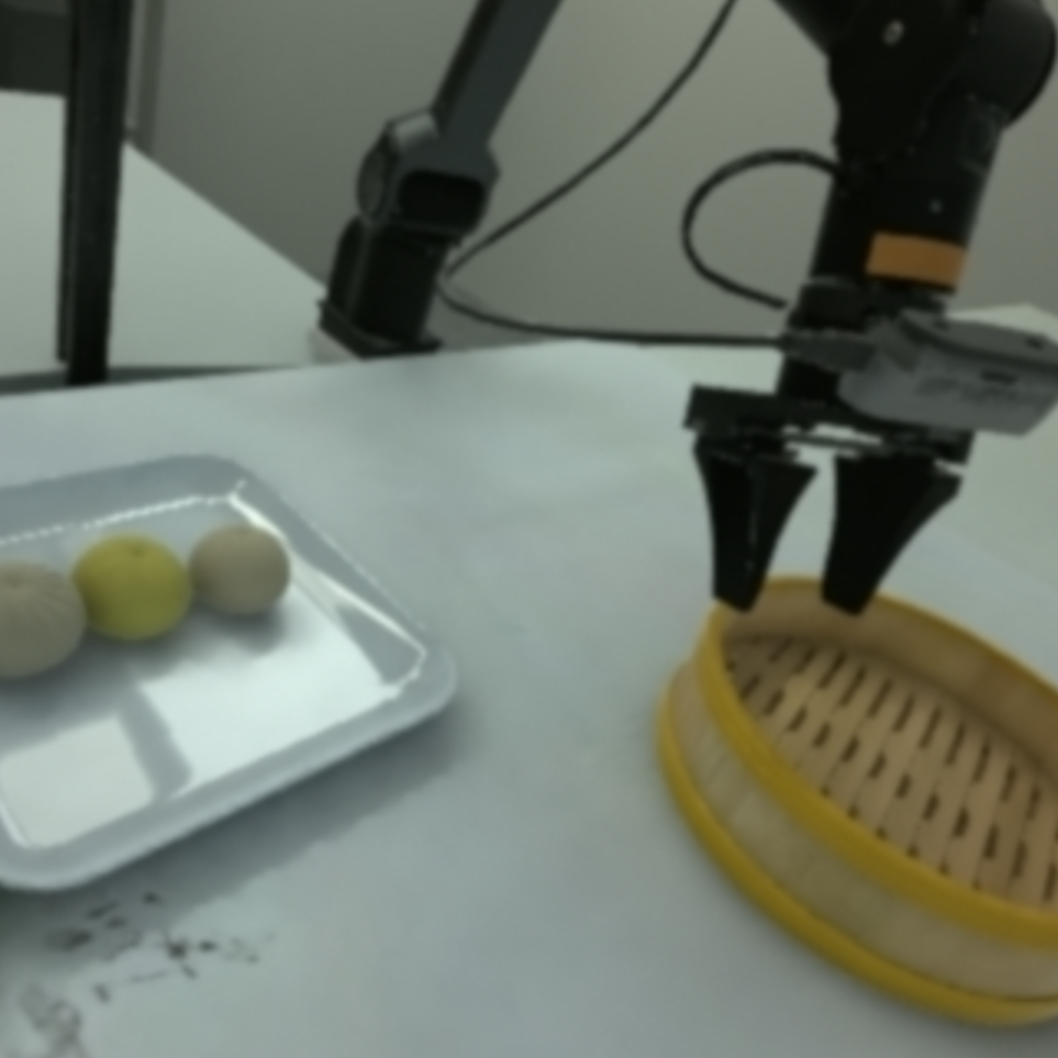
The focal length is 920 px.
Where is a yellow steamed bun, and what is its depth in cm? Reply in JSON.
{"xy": [113, 588], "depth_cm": 39.9}
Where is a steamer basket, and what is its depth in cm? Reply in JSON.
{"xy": [1010, 832], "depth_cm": 42.4}
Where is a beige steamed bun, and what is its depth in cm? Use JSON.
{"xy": [219, 575], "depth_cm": 42.8}
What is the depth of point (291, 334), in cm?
84.6
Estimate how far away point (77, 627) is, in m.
0.386
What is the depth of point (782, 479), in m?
0.363
